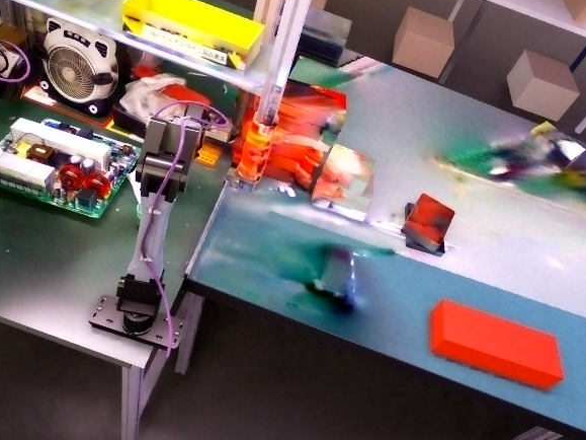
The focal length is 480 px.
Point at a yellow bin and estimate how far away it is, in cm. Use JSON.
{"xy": [239, 37], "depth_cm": 128.3}
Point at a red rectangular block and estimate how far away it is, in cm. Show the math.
Pixel: (496, 335)
Opposite edges: (430, 323), (561, 366)
Apparent span = sqrt((561 - 430)^2 + (366 - 323)^2) = 138 px
Actual span ≈ 33.8 cm
Depth = focal length * actual span / apparent span = 480 * 33.8 / 138 = 117.6 cm
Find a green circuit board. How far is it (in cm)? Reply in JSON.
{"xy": [36, 148], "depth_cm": 120.1}
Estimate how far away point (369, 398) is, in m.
1.88
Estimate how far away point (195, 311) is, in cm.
142.2
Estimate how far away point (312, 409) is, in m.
1.79
